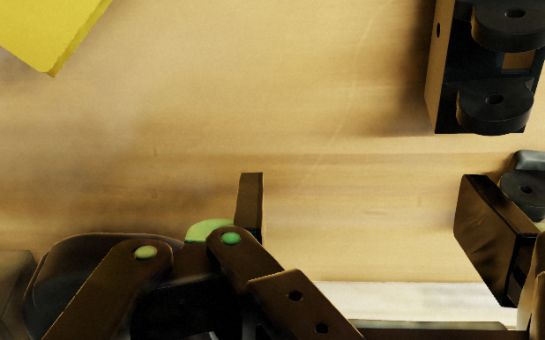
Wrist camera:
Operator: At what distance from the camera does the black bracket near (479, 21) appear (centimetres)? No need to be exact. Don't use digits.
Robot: Seventeen centimetres.
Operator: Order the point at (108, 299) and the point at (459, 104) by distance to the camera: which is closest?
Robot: The point at (108, 299).
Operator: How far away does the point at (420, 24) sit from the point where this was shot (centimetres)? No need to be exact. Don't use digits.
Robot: Twenty-three centimetres.
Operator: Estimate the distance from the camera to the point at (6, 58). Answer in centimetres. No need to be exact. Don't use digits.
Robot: Twenty-four centimetres.
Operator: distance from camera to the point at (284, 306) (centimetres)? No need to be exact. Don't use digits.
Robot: Nine centimetres.
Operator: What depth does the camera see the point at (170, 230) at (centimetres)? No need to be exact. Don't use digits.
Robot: Thirty-two centimetres.
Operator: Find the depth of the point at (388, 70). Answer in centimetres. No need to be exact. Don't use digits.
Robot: Twenty-four centimetres.
